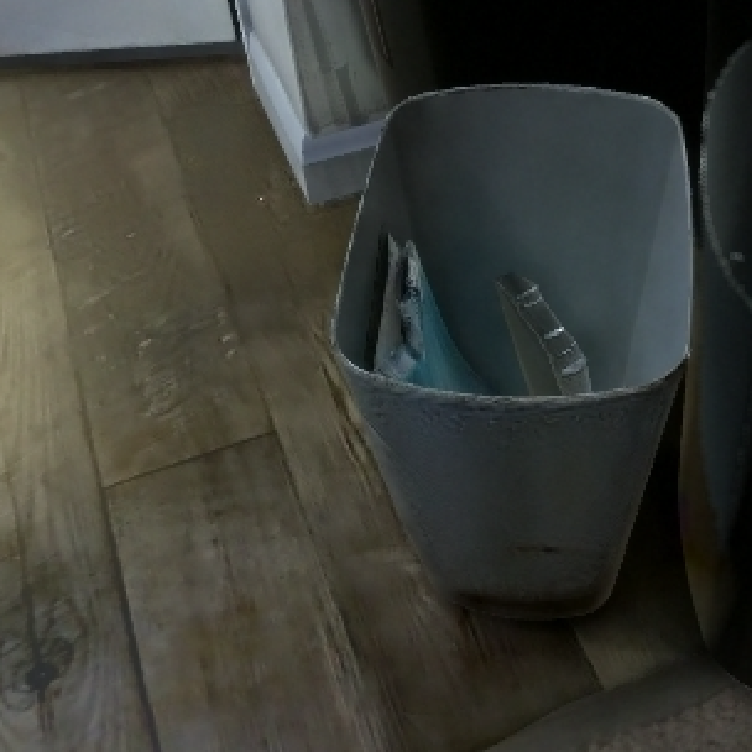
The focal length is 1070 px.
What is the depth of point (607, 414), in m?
0.561
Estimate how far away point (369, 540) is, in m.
0.862
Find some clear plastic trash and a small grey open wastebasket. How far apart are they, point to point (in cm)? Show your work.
Clear plastic trash: at (547, 362), depth ≈ 83.9 cm
Small grey open wastebasket: at (436, 181), depth ≈ 78.4 cm
Gap across the image ≈ 15.9 cm
Depth gap = 83.9 - 78.4 = 5.5 cm
Distance = √(gap across the image² + depth gap²) = √(15.9² + 5.5²) = 16.8 cm
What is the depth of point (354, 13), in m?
0.996
